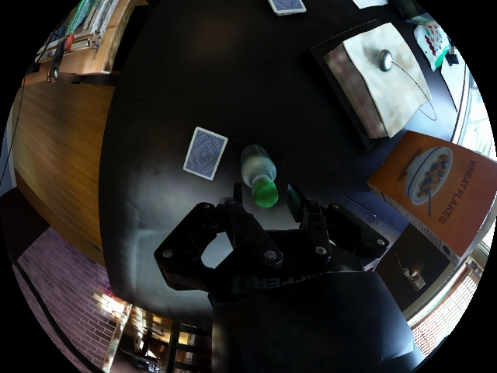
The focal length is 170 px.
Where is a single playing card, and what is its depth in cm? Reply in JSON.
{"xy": [207, 155], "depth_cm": 31.2}
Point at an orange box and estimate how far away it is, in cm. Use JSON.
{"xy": [429, 184], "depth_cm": 19.4}
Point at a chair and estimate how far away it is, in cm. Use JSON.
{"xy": [171, 352], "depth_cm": 59.1}
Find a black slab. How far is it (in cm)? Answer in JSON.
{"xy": [344, 107], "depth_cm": 25.0}
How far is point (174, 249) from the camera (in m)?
0.076
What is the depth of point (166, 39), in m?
0.213
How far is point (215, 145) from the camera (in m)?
0.305
